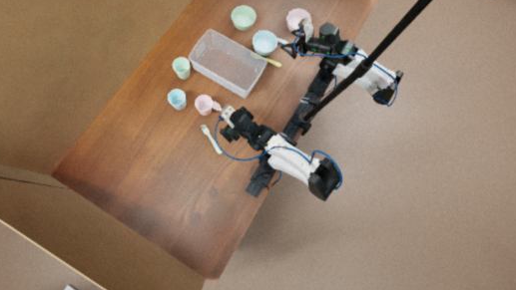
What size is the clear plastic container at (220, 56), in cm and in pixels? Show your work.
True size ≈ 32.3 cm
Edges: (195, 44), (257, 80)
Size in the image = √((257 − 195)² + (80 − 44)²) = 72 px
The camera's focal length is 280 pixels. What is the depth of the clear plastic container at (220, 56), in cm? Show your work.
Distance = focal length × true size / size in the image = 280 × 32.3 / 72 = 125.6 cm
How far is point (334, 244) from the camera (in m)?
1.850
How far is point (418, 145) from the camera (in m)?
2.025
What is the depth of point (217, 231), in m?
1.144
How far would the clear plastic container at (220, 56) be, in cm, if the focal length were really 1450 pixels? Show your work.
Distance = focal length × true size / size in the image = 1450 × 32.3 / 72 = 650.5 cm
